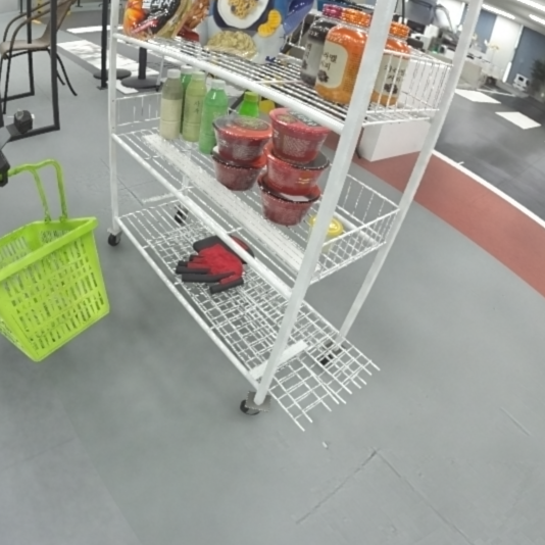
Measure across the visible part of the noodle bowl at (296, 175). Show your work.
Real size ≈ 9.5 cm
Edge pixels: (266, 165), (320, 175)
Size in the image = √((320 - 266)² + (175 - 165)²) = 55 px
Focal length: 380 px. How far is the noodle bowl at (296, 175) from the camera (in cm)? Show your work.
Depth = focal length · real size / size in the image = 380 · 9.5 / 55 = 65.6 cm
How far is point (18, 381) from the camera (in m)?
0.75
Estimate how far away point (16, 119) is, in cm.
49.1
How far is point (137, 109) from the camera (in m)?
2.11
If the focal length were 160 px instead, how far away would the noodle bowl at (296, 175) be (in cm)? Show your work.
Depth = focal length · real size / size in the image = 160 · 9.5 / 55 = 27.6 cm
